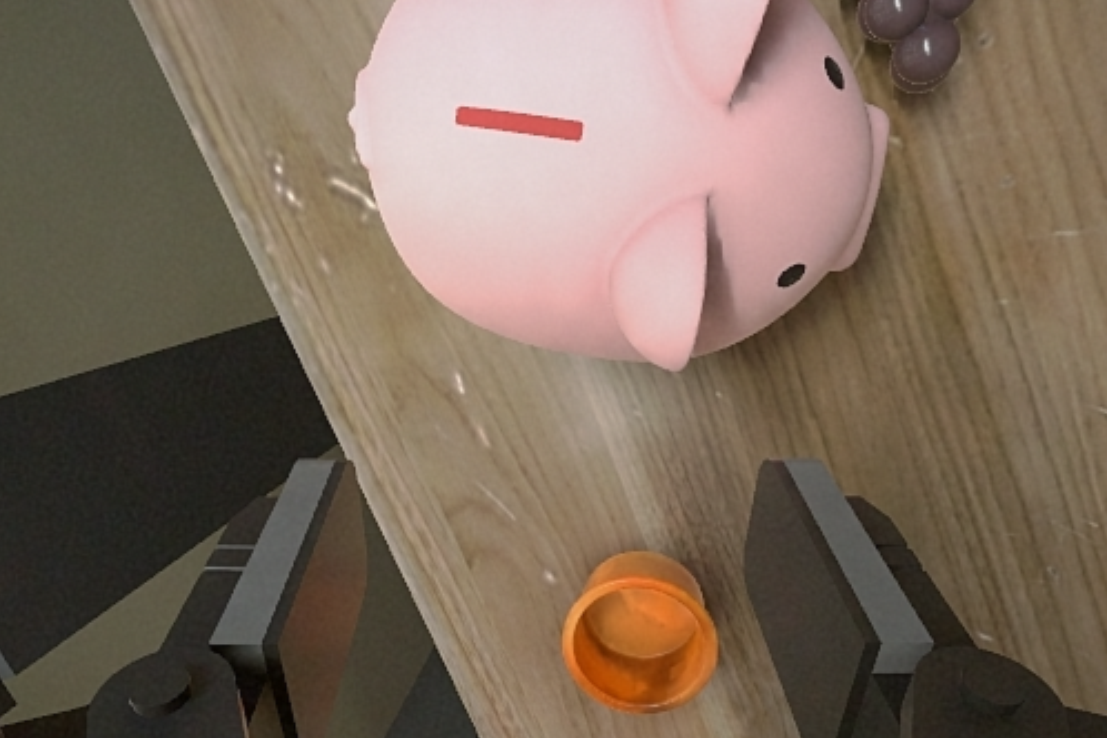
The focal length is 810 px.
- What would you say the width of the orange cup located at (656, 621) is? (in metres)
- about 0.058 m
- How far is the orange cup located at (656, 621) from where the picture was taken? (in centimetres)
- about 34.6 cm
